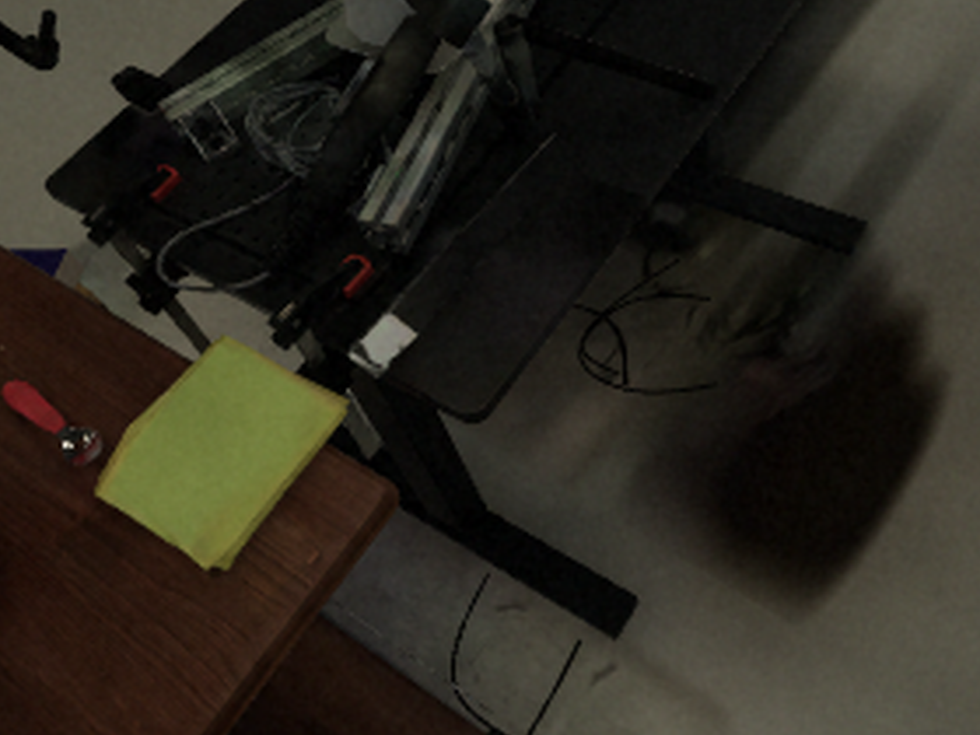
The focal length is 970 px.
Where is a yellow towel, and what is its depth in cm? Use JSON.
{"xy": [208, 477], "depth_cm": 73.4}
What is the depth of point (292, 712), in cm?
134.5
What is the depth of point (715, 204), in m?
1.76
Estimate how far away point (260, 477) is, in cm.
72.4
